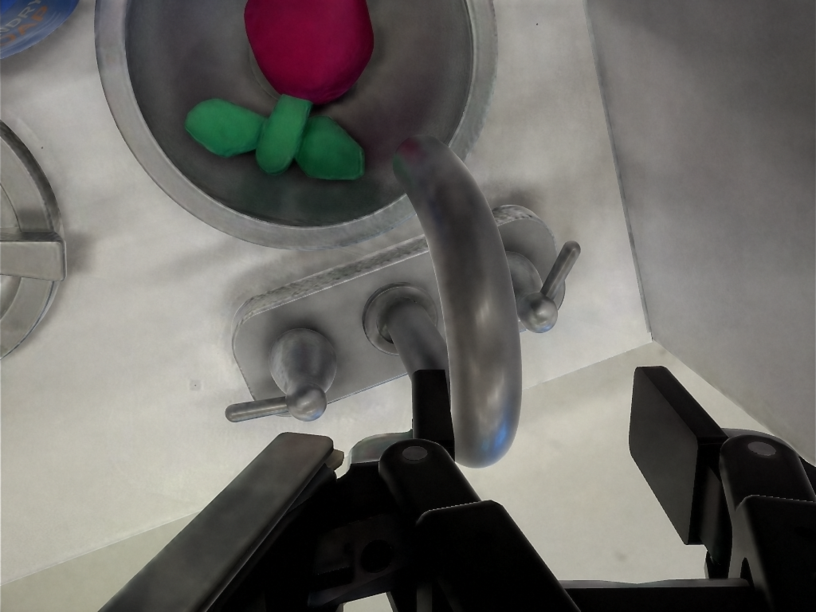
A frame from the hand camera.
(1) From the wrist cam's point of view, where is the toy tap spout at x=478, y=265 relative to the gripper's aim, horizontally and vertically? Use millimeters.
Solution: Go 12 millimeters left and 26 millimeters up.
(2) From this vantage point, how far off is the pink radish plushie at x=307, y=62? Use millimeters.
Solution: Maybe 318 millimeters.
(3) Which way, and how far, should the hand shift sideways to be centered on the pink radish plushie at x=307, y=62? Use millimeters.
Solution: About 72 millimeters left, I think.
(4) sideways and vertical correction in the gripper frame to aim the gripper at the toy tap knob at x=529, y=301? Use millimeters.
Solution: To center the toy tap knob at x=529, y=301 on the tool axis, the gripper moves 20 millimeters right and 15 millimeters down.
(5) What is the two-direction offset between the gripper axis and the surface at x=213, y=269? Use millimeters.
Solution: The in-plane displacement from the gripper axis to the surface at x=213, y=269 amounts to 116 millimeters left and 13 millimeters down.
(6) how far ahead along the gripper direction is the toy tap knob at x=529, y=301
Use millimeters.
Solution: Close to 127 millimeters.
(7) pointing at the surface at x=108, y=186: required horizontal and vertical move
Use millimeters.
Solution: Move 155 millimeters left and 26 millimeters up to align with the surface at x=108, y=186.
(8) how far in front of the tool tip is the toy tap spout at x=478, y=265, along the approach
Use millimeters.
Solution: 24 millimeters forward.
